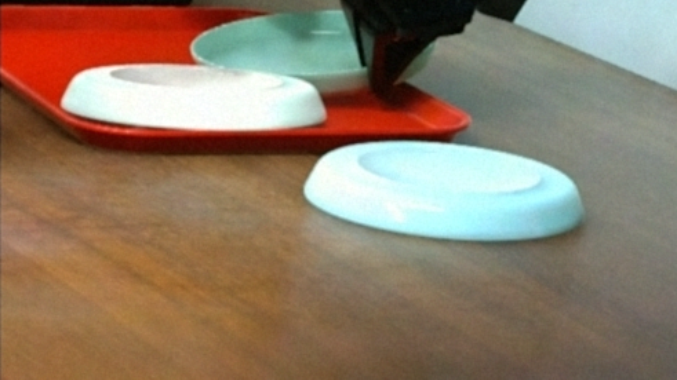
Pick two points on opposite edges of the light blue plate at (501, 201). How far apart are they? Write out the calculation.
True size ~ 17.7 cm
Opposite edges: (309, 177), (581, 205)
Size in the image = sqrt((581 - 309)**2 + (205 - 177)**2) = 273 px
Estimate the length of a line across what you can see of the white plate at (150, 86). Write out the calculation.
True size ~ 17.5 cm
Opposite edges: (66, 92), (321, 102)
Size in the image = sqrt((321 - 66)**2 + (102 - 92)**2) = 255 px
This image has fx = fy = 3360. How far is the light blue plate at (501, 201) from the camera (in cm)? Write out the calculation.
Depth = focal length * true size / size in the image = 3360 * 17.7 / 273 = 217.8 cm
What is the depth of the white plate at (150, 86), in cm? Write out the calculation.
Depth = focal length * true size / size in the image = 3360 * 17.5 / 255 = 230.6 cm
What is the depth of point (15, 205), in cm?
208.0
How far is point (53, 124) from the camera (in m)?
2.309
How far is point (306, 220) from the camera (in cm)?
211.8
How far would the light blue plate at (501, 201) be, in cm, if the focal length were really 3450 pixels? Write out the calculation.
Depth = focal length * true size / size in the image = 3450 * 17.7 / 273 = 223.7 cm
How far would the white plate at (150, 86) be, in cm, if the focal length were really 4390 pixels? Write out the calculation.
Depth = focal length * true size / size in the image = 4390 * 17.5 / 255 = 301.3 cm
